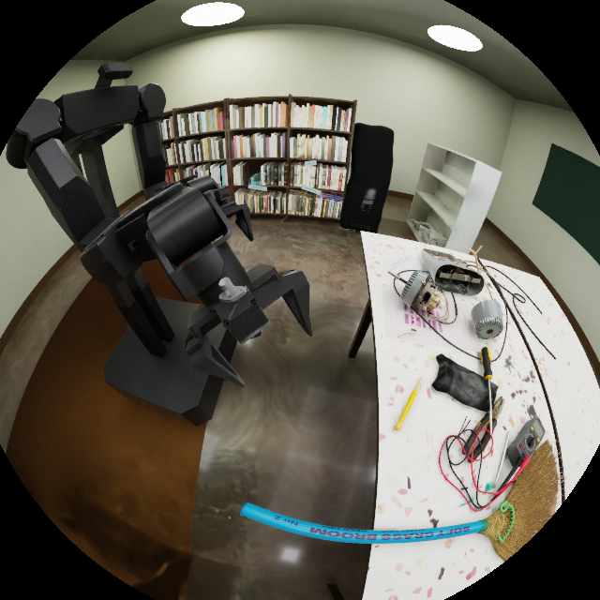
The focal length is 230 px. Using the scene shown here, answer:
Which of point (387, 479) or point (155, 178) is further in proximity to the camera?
point (155, 178)

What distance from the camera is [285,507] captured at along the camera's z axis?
70.7cm

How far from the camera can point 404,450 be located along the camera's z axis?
322 millimetres

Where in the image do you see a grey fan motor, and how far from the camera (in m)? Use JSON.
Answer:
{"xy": [421, 284], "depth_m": 0.509}

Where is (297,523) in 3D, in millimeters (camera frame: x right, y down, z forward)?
(-3, 327, 221)

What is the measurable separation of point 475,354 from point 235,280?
1.989 feet

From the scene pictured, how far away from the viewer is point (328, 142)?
1805mm

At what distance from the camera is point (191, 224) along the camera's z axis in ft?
0.585

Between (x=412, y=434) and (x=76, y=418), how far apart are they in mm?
1714

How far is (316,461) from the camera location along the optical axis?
0.874 m

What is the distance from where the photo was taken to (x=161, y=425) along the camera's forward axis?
2.992 ft

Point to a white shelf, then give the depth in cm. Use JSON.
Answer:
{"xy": [469, 194], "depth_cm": 138.5}

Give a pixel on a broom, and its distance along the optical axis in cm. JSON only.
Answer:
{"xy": [273, 520], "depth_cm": 22.2}

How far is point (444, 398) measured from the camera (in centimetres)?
39.1

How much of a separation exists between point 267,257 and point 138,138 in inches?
60.16

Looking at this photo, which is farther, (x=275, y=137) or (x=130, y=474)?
(x=275, y=137)

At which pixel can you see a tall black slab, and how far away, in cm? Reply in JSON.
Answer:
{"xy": [358, 181], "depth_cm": 202.6}

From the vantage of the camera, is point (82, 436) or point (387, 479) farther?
point (82, 436)

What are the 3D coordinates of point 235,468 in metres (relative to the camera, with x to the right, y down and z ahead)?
(-0.294, 0.770, 0.824)

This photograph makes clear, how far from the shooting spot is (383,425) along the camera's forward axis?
360 millimetres

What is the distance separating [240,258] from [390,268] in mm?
1506
